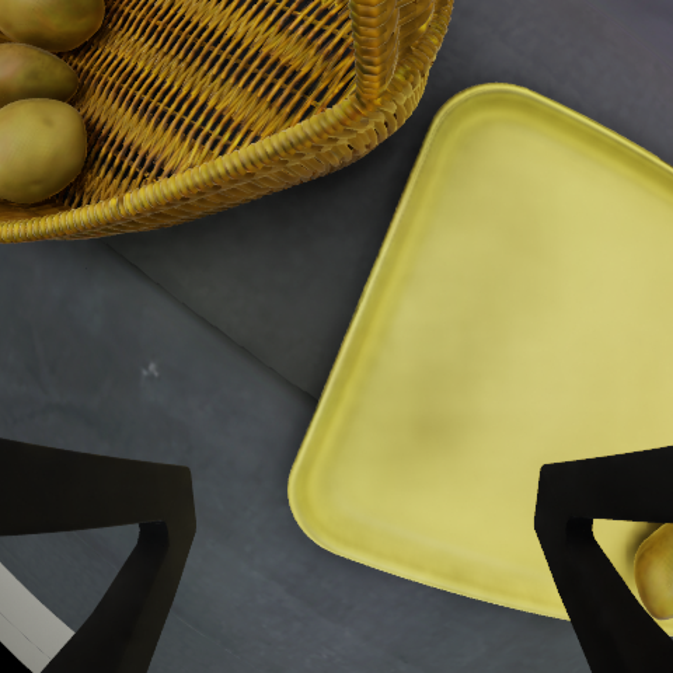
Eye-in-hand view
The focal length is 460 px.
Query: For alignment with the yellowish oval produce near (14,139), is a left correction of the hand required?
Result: yes
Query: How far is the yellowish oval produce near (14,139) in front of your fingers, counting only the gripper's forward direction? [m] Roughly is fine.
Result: 0.07 metres more.
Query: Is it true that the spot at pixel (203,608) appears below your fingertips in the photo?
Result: Yes.
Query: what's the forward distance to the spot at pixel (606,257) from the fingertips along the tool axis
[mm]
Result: Looks like 96 millimetres.
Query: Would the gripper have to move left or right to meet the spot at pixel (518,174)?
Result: Pretty sure it's right.
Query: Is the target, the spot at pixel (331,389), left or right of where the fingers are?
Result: Easy: left.
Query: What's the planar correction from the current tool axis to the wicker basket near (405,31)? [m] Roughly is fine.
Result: The gripper should go 0.01 metres to the right and 0.10 metres up.
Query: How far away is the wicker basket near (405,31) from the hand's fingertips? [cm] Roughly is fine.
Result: I estimate 10 centimetres.
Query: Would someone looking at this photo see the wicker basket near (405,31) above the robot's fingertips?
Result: Yes.
